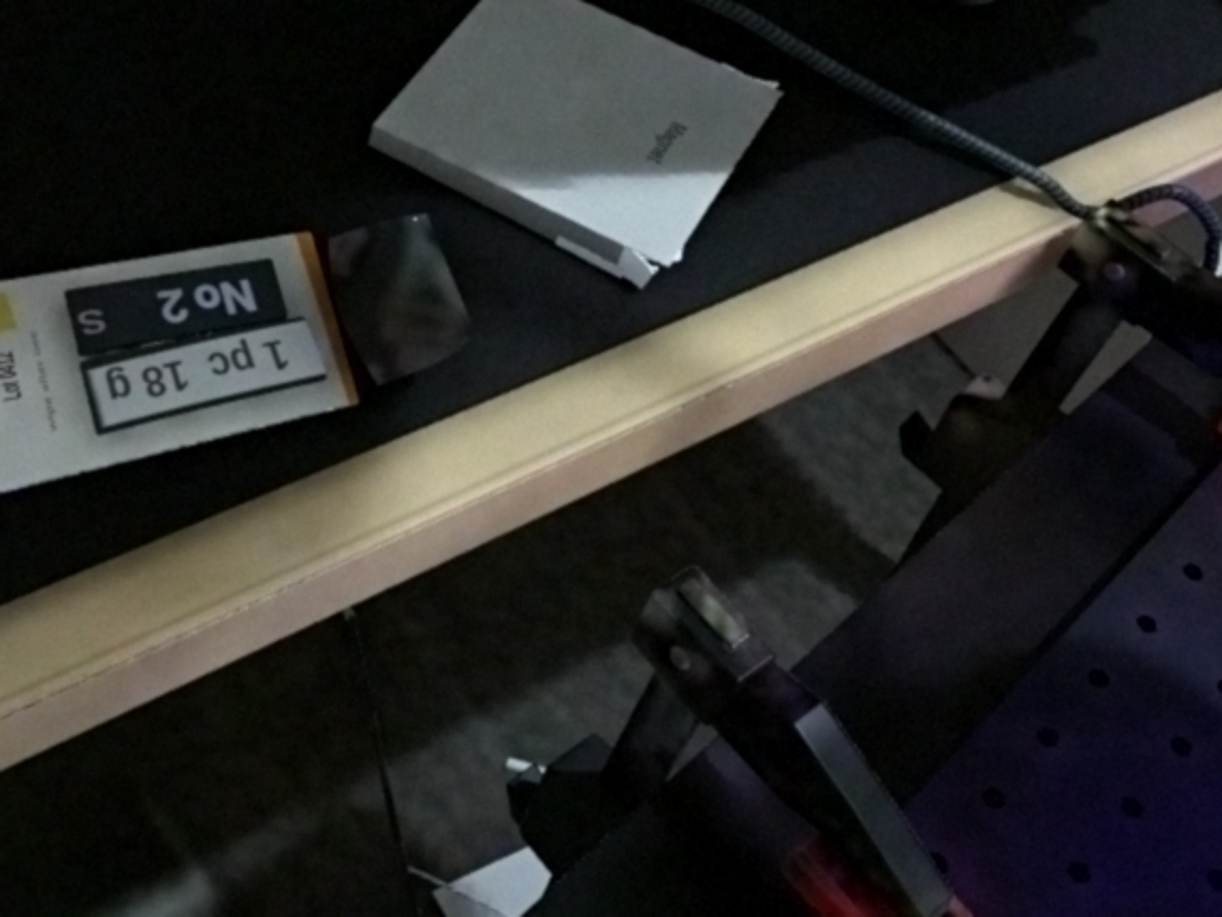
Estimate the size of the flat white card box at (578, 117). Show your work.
Physical span ≈ 8.9 cm
Edges: (442, 45), (717, 191)
Span in the image = √((717 - 442)² + (191 - 45)²) = 311 px
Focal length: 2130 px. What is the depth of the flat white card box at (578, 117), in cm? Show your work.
Distance from the camera = focal length × physical span / span in the image = 2130 × 8.9 / 311 = 61.0 cm
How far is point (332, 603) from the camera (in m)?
0.51
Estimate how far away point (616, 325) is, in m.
0.56
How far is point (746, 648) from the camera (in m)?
0.49
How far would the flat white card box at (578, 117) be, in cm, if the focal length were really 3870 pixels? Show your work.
Distance from the camera = focal length × physical span / span in the image = 3870 × 8.9 / 311 = 110.7 cm
